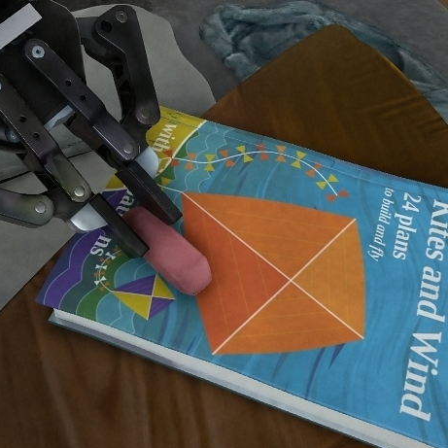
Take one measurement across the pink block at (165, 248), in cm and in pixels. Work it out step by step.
True size: about 5.9 cm
Endpoints: (127, 210), (204, 287)
Size in pixels = sqrt((204 - 127)^2 + (287 - 210)^2) = 109 px
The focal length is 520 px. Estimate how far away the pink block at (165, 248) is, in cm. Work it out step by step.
Depth = focal length * true size / size in pixels = 520 * 5.9 / 109 = 28.1 cm
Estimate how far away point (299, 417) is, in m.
0.27
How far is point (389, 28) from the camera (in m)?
1.22
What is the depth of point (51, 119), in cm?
23.9
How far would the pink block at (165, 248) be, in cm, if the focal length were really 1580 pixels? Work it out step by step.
Depth = focal length * true size / size in pixels = 1580 * 5.9 / 109 = 85.5 cm
